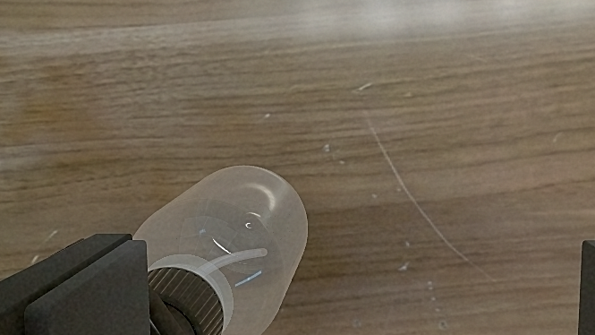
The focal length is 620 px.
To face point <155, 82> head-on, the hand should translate 101 millimetres to the left and 45 millimetres up.
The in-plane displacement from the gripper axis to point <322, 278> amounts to 17 millimetres to the left and 56 millimetres down.
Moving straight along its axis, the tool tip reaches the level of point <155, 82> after 205 millimetres.
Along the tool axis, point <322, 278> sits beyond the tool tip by 206 millimetres.
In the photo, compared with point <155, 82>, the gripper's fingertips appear lower.
